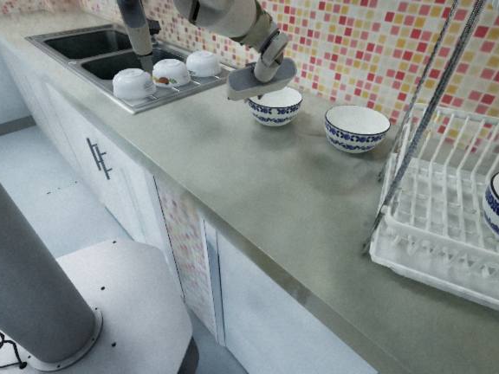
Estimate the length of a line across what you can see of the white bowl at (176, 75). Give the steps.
Physical span ≈ 12.7 cm
Opposite edges: (152, 73), (188, 73)
Span in pixels = 188 − 152 = 36 px
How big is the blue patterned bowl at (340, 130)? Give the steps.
Physical span ≈ 14.6 cm
Opposite edges: (325, 128), (389, 128)
Span in pixels = 389 − 325 = 64 px
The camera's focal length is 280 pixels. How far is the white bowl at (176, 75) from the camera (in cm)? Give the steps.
Distance = focal length × physical span ÷ span in pixels = 280 × 12.7 ÷ 36 = 98.8 cm
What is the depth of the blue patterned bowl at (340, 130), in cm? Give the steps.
Distance = focal length × physical span ÷ span in pixels = 280 × 14.6 ÷ 64 = 63.9 cm
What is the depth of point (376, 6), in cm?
71.8
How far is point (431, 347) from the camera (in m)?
0.367
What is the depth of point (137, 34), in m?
0.614
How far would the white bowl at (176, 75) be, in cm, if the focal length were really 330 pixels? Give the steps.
Distance = focal length × physical span ÷ span in pixels = 330 × 12.7 ÷ 36 = 116.4 cm
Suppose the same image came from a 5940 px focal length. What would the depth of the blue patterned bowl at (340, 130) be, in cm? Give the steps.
Distance = focal length × physical span ÷ span in pixels = 5940 × 14.6 ÷ 64 = 1355.1 cm
